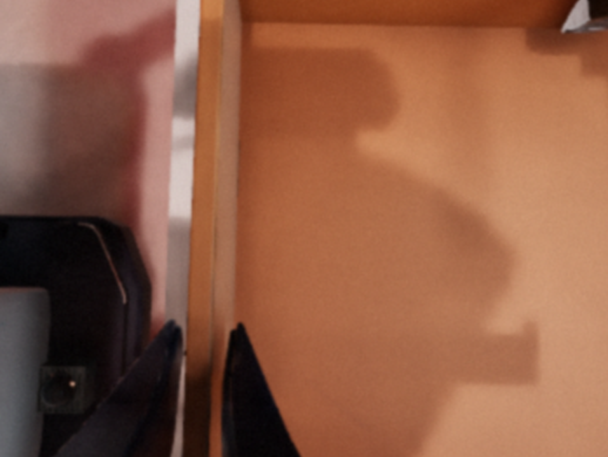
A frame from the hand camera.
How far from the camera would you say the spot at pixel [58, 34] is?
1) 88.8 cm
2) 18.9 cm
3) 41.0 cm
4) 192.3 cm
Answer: 1) 88.8 cm
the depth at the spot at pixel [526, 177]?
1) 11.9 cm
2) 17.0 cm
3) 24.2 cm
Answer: 2) 17.0 cm
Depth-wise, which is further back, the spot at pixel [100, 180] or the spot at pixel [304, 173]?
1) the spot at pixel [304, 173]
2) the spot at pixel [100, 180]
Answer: 2) the spot at pixel [100, 180]
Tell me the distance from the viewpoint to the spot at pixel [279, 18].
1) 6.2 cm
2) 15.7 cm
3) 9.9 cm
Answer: 2) 15.7 cm
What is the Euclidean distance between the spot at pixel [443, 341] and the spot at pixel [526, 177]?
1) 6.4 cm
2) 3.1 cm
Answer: 1) 6.4 cm
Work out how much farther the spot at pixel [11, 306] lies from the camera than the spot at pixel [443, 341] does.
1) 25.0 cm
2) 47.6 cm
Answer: 2) 47.6 cm
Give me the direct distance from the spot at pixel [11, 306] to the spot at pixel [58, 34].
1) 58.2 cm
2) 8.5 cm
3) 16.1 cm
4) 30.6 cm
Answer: 1) 58.2 cm
